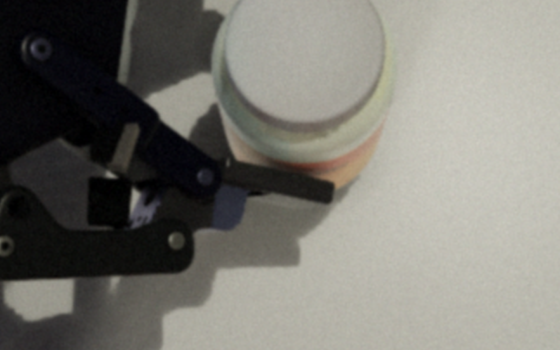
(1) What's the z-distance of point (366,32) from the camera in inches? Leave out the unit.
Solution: 13.0
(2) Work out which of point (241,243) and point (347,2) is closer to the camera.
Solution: point (347,2)
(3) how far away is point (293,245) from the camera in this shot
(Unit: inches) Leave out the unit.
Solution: 16.5
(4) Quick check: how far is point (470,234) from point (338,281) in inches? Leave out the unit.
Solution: 1.8
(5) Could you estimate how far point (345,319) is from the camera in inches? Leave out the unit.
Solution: 16.4
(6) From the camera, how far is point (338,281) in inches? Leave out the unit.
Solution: 16.5
